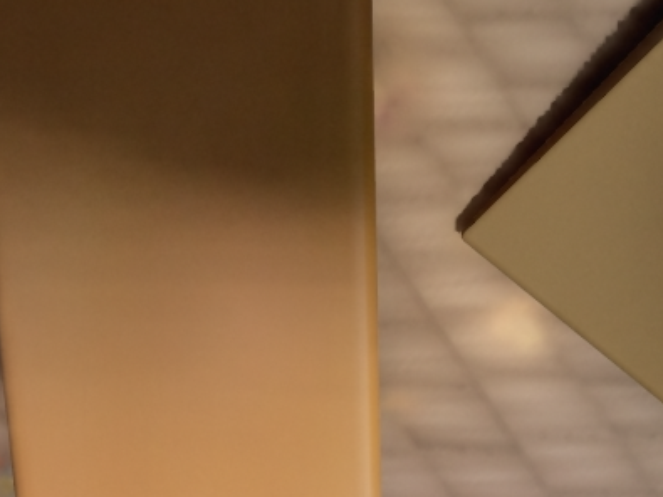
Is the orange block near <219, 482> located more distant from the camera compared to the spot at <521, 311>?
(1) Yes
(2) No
(2)
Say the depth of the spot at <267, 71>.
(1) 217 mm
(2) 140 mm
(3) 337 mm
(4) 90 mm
(2)
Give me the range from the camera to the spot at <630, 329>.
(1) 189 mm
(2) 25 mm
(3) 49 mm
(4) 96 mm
(1)
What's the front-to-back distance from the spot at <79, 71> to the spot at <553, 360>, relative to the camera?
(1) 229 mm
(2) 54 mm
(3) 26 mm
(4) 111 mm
(2)
